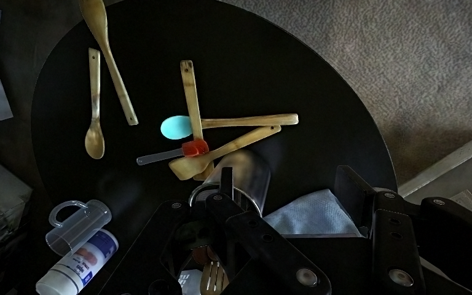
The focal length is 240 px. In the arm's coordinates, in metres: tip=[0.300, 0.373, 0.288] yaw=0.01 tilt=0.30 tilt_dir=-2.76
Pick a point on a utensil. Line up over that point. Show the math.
Utensil: at (200, 146)
Spot straight below the gripper: (301, 83)
Offset right in the image ≈ -0.211 m
Offset up in the image ≈ -0.145 m
Image right, in the arm's axes = (cos(yaw), sin(yaw)) = (cos(0.01), sin(0.01)) = (1.000, 0.010)
Image up, in the arm's axes = (-sin(yaw), cos(yaw)) = (-0.010, 1.000)
Move = offset right × image right + offset up × image up = -0.211 × (1.000, 0.010) + (-0.145) × (-0.010, 1.000) = (-0.210, -0.147) m
New position = tip + move = (0.300, 0.373) + (-0.210, -0.147) = (0.090, 0.226) m
Length of the move = √((-0.210)² + (-0.147)²) = 0.256 m
Lined up already (within 0.02 m)? 0.256 ≥ 0.02, so no
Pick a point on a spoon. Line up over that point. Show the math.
Spoon: at (294, 120)
Spot straight below the gripper: (301, 83)
Offset right in the image ≈ -0.008 m
Offset up in the image ≈ -0.066 m
Image right, in the arm's axes = (cos(yaw), sin(yaw)) = (cos(0.01), sin(0.01)) = (1.000, 0.010)
Image up, in the arm's axes = (-sin(yaw), cos(yaw)) = (-0.010, 1.000)
Move = offset right × image right + offset up × image up = -0.008 × (1.000, 0.010) + (-0.066) × (-0.010, 1.000) = (-0.007, -0.066) m
New position = tip + move = (0.300, 0.373) + (-0.007, -0.066) = (0.293, 0.307) m
Length of the move = √((-0.007)² + (-0.066)²) = 0.066 m
Lined up already (within 0.02 m)? 0.066 ≥ 0.02, so no
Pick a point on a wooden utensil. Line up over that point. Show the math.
Wooden utensil: at (201, 163)
Spot straight below the gripper: (301, 83)
Offset right in the image ≈ -0.218 m
Offset up in the image ≈ -0.195 m
Image right, in the arm's axes = (cos(yaw), sin(yaw)) = (cos(0.01), sin(0.01)) = (1.000, 0.010)
Image up, in the arm's axes = (-sin(yaw), cos(yaw)) = (-0.010, 1.000)
Move = offset right × image right + offset up × image up = -0.218 × (1.000, 0.010) + (-0.195) × (-0.010, 1.000) = (-0.216, -0.197) m
New position = tip + move = (0.300, 0.373) + (-0.216, -0.197) = (0.084, 0.176) m
Length of the move = √((-0.216)² + (-0.197)²) = 0.292 m
Lined up already (within 0.02 m)? 0.292 ≥ 0.02, so no
